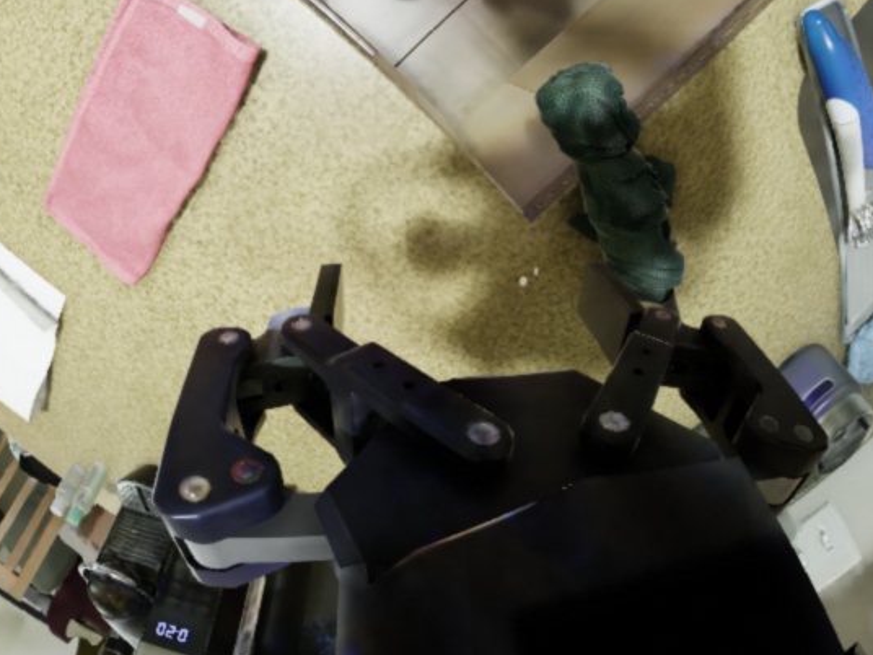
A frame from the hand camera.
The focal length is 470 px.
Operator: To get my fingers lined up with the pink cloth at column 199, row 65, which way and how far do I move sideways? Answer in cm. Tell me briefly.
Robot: Approximately 17.6 centimetres to the left.
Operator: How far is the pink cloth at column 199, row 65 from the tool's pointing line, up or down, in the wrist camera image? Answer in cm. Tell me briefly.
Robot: About 8.2 centimetres up.
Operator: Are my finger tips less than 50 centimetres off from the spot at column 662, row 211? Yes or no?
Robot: Yes
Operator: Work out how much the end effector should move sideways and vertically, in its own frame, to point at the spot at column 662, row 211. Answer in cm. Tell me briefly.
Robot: It's 18.9 centimetres to the right and 2.1 centimetres down.
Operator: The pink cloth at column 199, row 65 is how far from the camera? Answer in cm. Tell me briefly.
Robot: Its depth is about 32.7 centimetres.
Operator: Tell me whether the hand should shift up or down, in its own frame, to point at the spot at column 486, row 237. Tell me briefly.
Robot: It's down.
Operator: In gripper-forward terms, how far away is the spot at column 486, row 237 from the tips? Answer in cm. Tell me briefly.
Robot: 21.2 centimetres more.
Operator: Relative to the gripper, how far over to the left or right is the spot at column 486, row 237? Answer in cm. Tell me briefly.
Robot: Probably 6.0 centimetres to the right.
